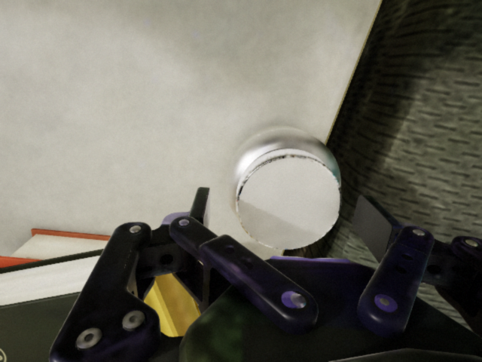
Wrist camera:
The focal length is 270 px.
Question: how far to strafe and how far to raise or lower to aim at pixel x=334, y=105
Tell me briefly.
Answer: 4.5 centimetres right and 4.9 centimetres up, then it's aligned.

Question: How big a vertical shift, in the gripper frame, aims the gripper at pixel x=76, y=49? Tell me briefly.
Answer: 8.7 centimetres up relative to the gripper axis.

Question: left or right of the jaws: pixel x=76, y=49
Tell me briefly.
Answer: Going by the photo, left.

